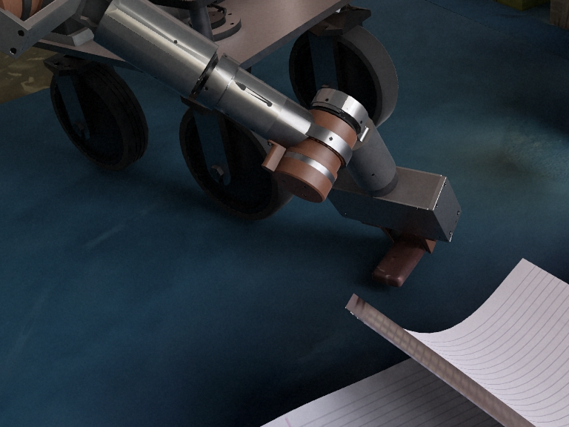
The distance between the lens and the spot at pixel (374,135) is 778 millimeters.
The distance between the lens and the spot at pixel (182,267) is 1065 millimeters.
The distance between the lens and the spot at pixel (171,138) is 1374 millimeters.
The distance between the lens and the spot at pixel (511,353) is 717 millimeters.
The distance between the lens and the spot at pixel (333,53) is 1155 millimeters.
